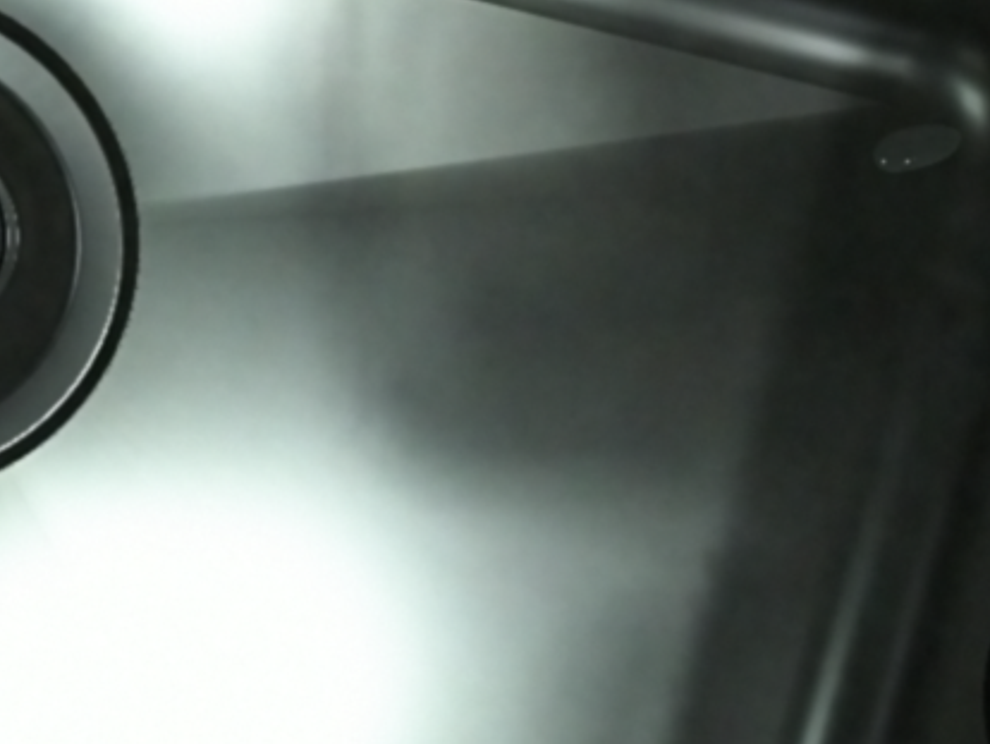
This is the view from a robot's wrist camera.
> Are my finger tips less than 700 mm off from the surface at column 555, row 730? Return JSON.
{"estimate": true}
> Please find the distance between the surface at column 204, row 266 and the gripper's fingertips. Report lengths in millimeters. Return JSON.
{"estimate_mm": 310}
